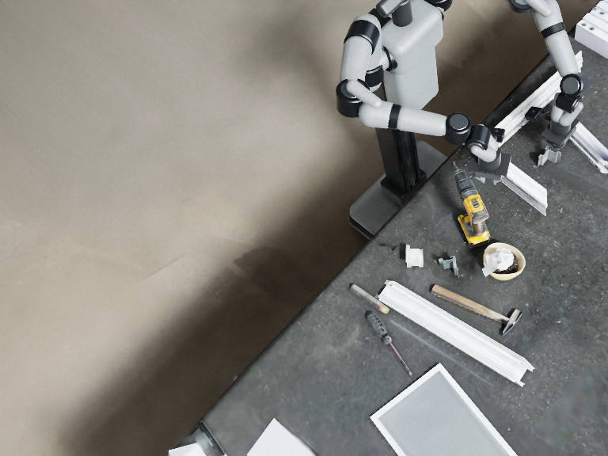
What distance is the long white profile seen at (428, 318) from the camera at? Answer in a sentence.
The camera is 2.24 m from the long white profile seen at (428, 318).
What distance is the spot at (247, 253) from the camera at? Answer in a sentence.
The camera is 3.52 m from the spot at (247, 253).
What distance is the grey handled screwdriver seen at (378, 324) from the camera at? Answer in a sentence.
The camera is 2.25 m from the grey handled screwdriver seen at (378, 324).
What distance is the yellow cordless drill seen at (471, 224) from the camera at? Answer in a sentence.
The camera is 2.26 m from the yellow cordless drill seen at (471, 224).
What distance is the spot at (476, 260) from the camera at? Answer in a sentence.
The camera is 2.31 m from the spot at (476, 260).
What distance is the wooden handled hammer seen at (458, 300) from the camera at? Answer in a sentence.
The camera is 2.24 m from the wooden handled hammer seen at (458, 300).
Depth check: is the spot at (564, 235) in front of the spot at (182, 209) from the camera's point of view? True or false?
true
